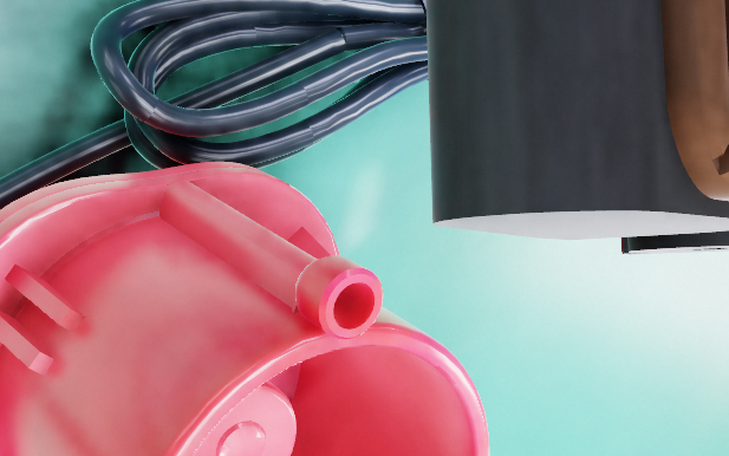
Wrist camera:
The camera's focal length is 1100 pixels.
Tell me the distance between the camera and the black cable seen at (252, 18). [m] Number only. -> 0.164
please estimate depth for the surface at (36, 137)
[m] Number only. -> 0.156
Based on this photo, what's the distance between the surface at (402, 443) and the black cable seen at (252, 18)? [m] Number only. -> 0.067
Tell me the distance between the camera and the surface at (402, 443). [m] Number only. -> 0.138
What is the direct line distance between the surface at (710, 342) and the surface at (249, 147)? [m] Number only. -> 0.151
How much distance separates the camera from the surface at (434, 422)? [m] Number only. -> 0.131
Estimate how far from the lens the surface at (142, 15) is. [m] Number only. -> 0.154
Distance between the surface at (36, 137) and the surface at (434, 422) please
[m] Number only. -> 0.069
